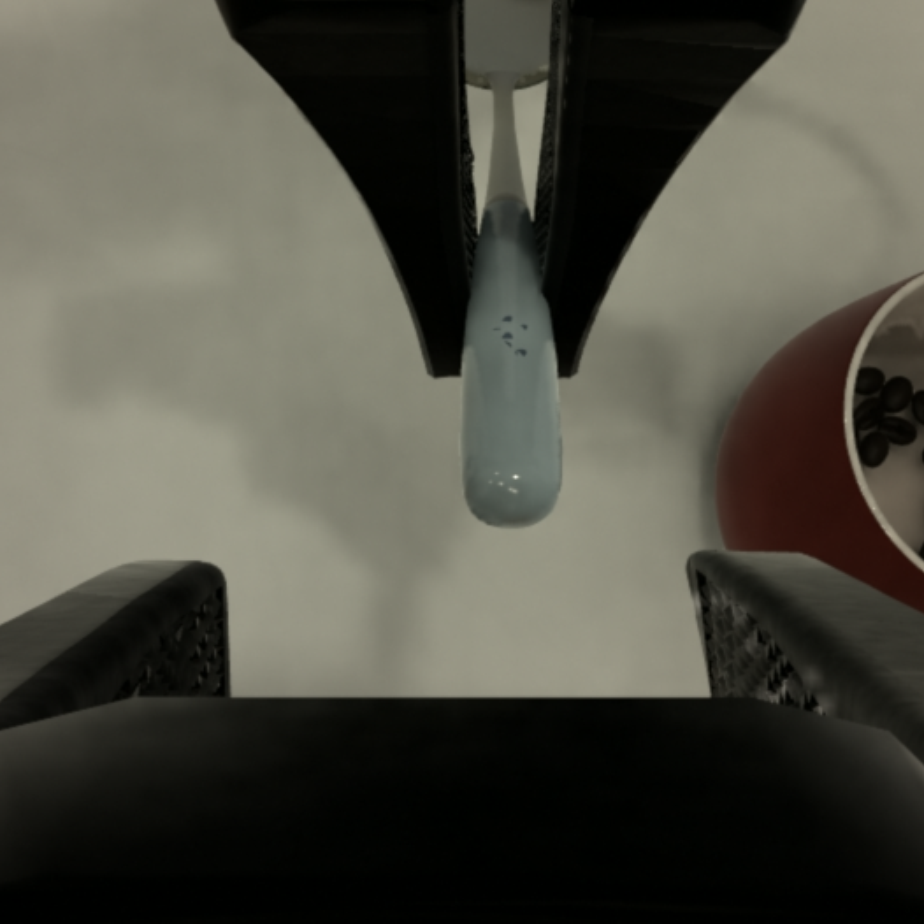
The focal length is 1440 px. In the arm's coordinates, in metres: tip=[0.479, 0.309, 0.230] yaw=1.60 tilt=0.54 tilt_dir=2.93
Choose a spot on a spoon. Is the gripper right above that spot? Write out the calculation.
Spoon: at (498, 480)
Going straight down, the gripper lands at: (339, 751)
Offset right in the image ≈ 0.007 m
Offset up in the image ≈ 0.022 m
Image right, in the arm's axes = (cos(yaw), sin(yaw)) = (cos(1.60), sin(1.60)) = (-0.029, 1.000)
Image up, in the arm's axes = (-sin(yaw), cos(yaw)) = (-1.000, -0.029)
Move = offset right · image right + offset up · image up = 0.007 · (-0.029, 1.000) + 0.022 · (-1.000, -0.029) = (-0.022, 0.006) m
Goal = tip + move = (0.479, 0.309) + (-0.022, 0.006) = (0.457, 0.315) m
Length of the move = √((-0.022)² + 0.006²) = 0.023 m
Lined up (within 0.02 m)? 0.023 ≥ 0.02, so no
